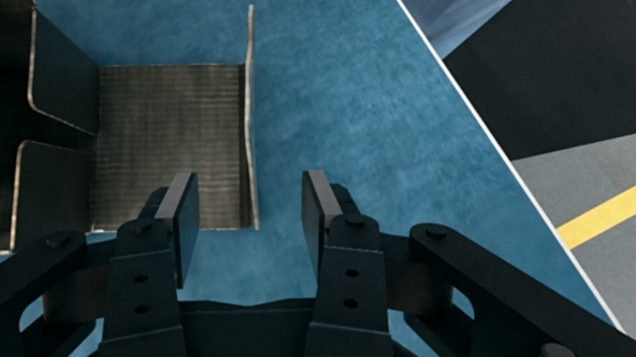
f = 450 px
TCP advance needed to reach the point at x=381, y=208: 10 centimeters
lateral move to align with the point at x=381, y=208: right: 8 centimeters
